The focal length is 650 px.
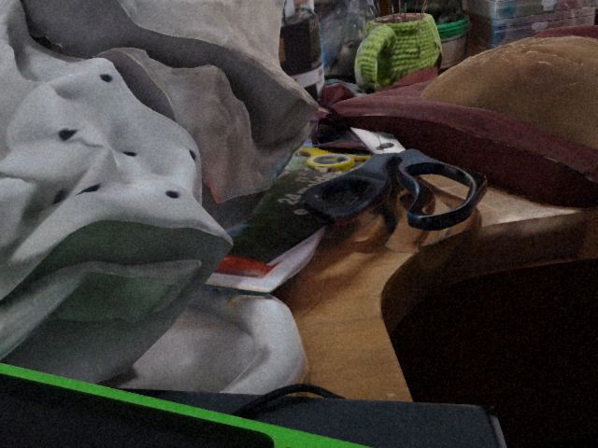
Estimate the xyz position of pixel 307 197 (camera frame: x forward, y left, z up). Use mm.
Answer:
(426, -6, 17)

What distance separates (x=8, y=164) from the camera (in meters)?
0.248

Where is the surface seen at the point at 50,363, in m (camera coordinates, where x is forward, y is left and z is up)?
(0.276, 0.105, -0.059)

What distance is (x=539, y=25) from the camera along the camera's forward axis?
2.481ft

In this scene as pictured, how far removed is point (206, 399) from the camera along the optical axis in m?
0.248

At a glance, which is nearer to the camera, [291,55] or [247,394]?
[247,394]

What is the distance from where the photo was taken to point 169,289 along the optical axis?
25.7cm

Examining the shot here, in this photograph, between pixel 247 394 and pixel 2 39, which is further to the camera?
pixel 2 39

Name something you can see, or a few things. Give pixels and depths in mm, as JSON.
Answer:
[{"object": "magazine", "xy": [304, 254], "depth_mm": 360}, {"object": "tan cloth mound", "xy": [544, 97], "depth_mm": 467}, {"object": "large dark handled scissors", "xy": [391, 152], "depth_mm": 493}, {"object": "green textured container", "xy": [389, 60], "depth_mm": 679}]

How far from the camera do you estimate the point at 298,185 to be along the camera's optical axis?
1.538 ft

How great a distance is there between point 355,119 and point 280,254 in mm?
235

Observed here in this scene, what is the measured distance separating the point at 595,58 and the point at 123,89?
0.354 meters

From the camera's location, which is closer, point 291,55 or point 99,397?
point 99,397

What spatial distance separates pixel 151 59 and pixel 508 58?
1.043ft

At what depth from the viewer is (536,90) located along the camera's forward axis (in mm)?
479

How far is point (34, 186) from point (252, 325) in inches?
4.83

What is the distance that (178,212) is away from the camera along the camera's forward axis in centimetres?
25.9

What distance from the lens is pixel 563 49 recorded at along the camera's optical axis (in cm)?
50.2
